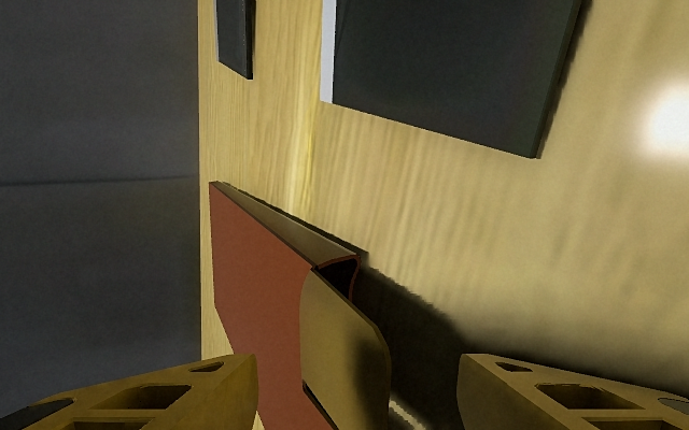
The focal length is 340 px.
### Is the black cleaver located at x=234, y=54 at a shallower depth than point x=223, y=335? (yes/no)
Yes.

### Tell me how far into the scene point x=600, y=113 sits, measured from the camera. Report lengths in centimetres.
6.3 centimetres.

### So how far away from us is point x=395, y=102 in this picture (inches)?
4.0 inches.

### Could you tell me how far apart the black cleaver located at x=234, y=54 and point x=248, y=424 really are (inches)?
8.6 inches.

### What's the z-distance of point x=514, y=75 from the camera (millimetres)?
71 millimetres.

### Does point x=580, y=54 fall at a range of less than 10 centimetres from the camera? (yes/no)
Yes.

